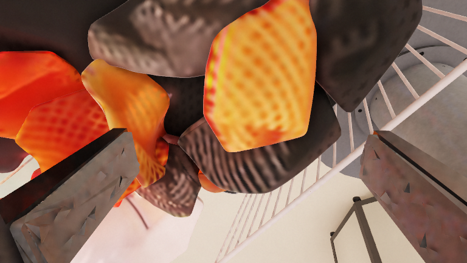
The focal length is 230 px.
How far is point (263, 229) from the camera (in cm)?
30.5
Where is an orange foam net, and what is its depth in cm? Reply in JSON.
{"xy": [265, 45], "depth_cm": 12.0}
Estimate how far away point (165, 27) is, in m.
0.138
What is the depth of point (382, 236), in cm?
101.5
